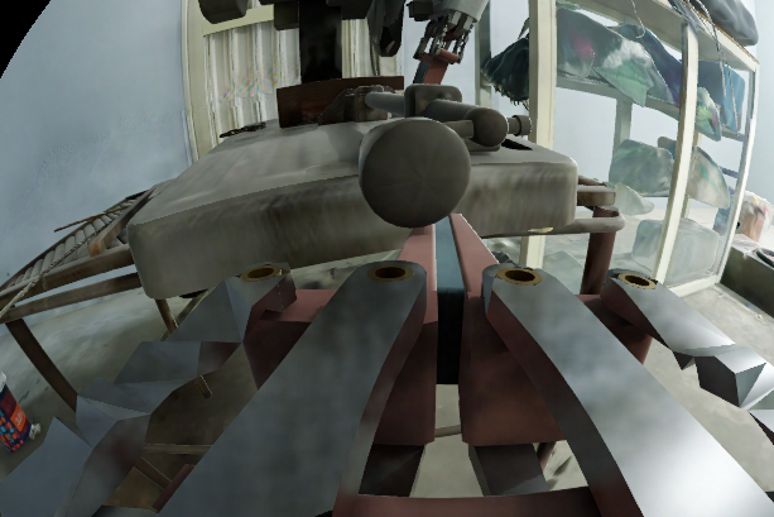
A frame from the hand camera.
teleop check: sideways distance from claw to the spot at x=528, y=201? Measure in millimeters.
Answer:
53 right
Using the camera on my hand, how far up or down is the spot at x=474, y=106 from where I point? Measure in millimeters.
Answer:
50 up
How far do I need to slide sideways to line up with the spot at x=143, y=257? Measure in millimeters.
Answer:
147 left
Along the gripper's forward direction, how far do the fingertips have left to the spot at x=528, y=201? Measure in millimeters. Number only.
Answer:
87
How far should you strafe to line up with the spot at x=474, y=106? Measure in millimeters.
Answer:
15 right
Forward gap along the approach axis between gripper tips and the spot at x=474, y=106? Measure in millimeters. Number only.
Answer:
40
